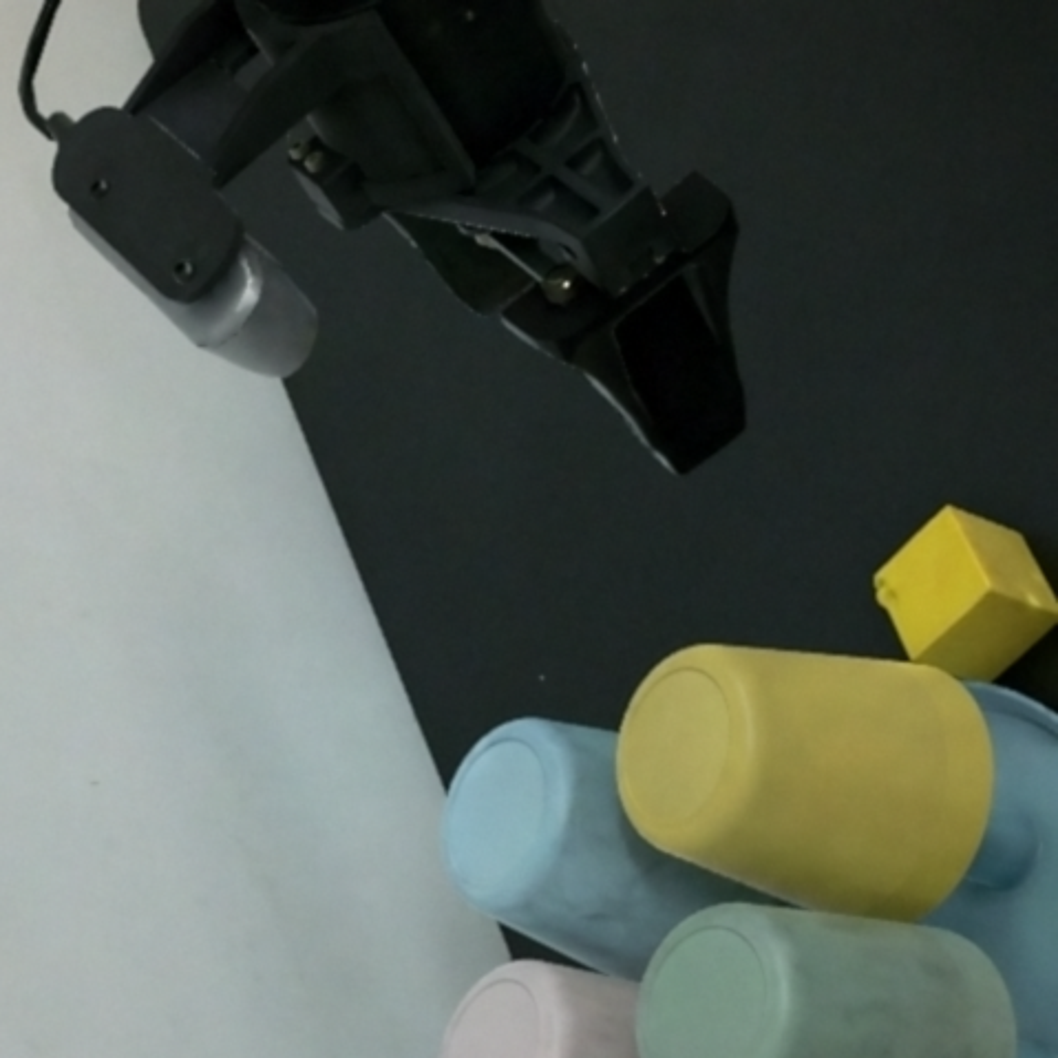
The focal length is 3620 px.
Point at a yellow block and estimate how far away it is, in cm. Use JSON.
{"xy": [981, 577], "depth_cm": 103.9}
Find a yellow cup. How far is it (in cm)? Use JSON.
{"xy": [794, 785], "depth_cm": 95.3}
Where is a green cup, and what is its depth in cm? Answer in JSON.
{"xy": [805, 999], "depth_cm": 92.5}
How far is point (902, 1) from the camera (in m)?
1.163
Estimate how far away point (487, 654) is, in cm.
125.7
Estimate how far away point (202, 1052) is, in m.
1.092
